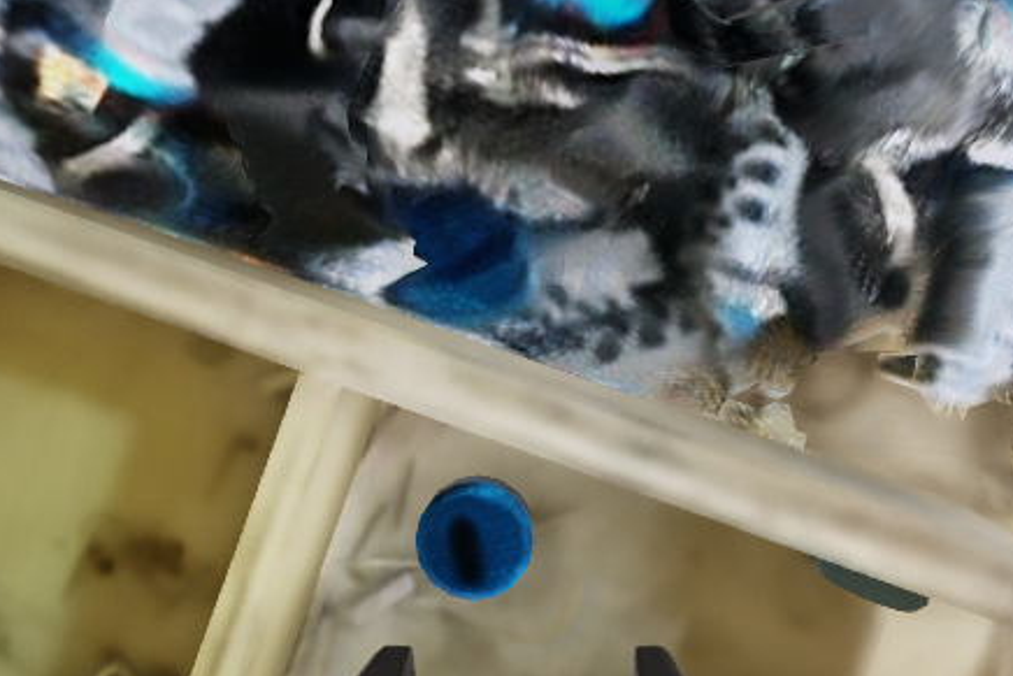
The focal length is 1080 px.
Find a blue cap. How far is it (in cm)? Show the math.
Location: (470, 516)
Endpoints: (460, 597), (490, 477)
Size in the image = √((490 − 460)² + (597 − 477)²) = 124 px
True size ≈ 1.6 cm
Depth = focal length × true size / size in the image = 1080 × 1.6 / 124 = 13.9 cm
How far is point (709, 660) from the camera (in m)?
0.148
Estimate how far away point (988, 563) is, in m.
0.114
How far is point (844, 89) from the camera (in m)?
0.114
